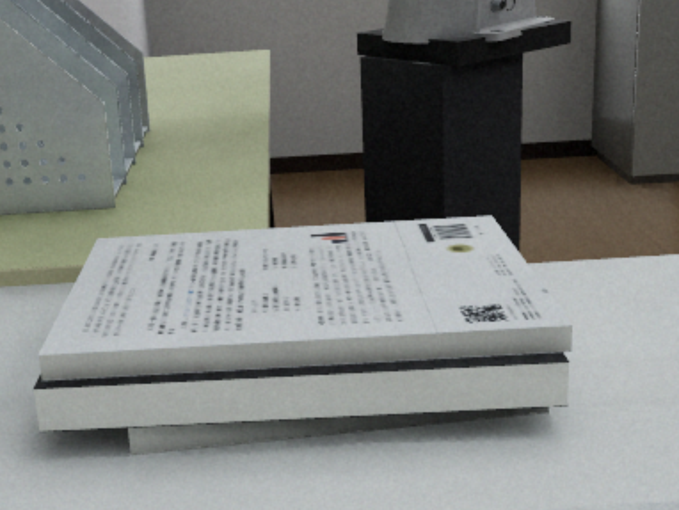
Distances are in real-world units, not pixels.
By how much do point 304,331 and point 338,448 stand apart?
5.9 centimetres

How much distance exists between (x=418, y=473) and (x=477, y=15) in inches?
32.03

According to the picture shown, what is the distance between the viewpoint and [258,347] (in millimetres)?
486

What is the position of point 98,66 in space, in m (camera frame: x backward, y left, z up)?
(-0.984, 0.237, 0.185)

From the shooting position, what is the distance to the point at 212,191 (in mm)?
901

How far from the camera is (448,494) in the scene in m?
0.456

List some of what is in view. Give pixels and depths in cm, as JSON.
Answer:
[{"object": "desk file rack", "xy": [25, 111], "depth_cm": 82.7}, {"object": "white book", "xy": [372, 276], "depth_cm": 56.6}]

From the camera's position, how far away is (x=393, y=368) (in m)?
0.487

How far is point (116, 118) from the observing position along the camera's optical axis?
3.016ft

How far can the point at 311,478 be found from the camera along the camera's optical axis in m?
0.470

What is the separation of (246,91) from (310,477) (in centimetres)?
100.9

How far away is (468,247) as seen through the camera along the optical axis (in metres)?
0.606

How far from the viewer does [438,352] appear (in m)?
0.494

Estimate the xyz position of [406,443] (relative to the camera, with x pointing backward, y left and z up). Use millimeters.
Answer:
(-499, -32, -91)
